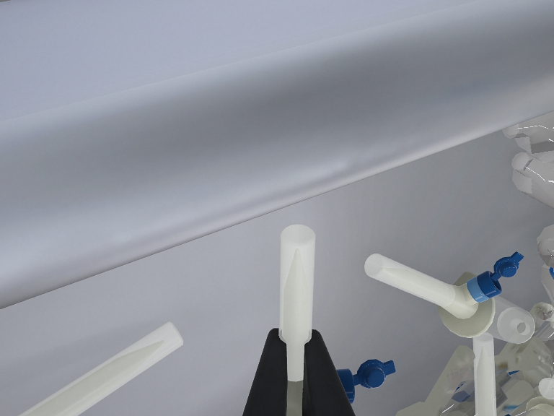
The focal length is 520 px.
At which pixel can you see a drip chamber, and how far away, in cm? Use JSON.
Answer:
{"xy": [480, 303], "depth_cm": 15.8}

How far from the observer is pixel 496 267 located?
0.489 ft

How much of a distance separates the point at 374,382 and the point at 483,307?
59 millimetres

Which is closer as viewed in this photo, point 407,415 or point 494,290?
point 494,290

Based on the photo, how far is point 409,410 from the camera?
202 mm

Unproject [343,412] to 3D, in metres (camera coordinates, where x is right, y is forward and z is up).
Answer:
(0.011, 0.084, -0.033)

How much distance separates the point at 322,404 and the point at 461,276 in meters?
0.094

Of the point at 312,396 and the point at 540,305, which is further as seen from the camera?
the point at 540,305

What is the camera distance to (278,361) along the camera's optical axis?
0.317 feet

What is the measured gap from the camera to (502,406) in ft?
0.667

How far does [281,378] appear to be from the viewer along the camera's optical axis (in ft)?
0.302

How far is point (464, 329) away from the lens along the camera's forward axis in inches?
6.23

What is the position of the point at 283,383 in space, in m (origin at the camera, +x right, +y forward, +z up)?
(0.001, 0.091, -0.031)

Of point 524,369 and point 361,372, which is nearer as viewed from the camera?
point 361,372

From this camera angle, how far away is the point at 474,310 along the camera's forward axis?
15.7 cm

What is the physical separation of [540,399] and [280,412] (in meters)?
0.123

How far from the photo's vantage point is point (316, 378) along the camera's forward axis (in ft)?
0.302

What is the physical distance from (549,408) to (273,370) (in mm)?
115
